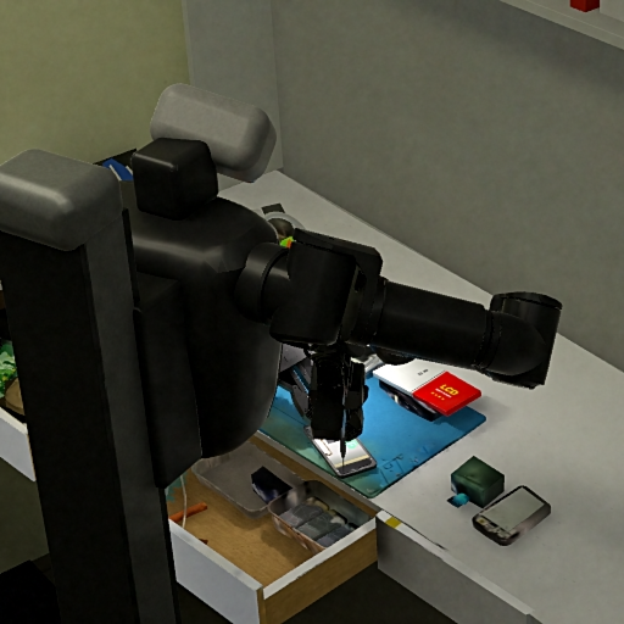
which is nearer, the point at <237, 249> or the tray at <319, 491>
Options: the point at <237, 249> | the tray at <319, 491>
the point at <237, 249>

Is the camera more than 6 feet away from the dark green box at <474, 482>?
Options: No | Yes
Yes

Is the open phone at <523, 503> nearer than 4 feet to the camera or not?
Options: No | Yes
No

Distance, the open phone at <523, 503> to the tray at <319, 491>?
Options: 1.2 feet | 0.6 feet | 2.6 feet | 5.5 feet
1.2 feet

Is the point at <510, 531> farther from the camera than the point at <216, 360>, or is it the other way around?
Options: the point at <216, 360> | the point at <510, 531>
the point at <510, 531>

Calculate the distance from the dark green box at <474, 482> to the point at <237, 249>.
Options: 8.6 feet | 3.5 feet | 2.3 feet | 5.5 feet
2.3 feet

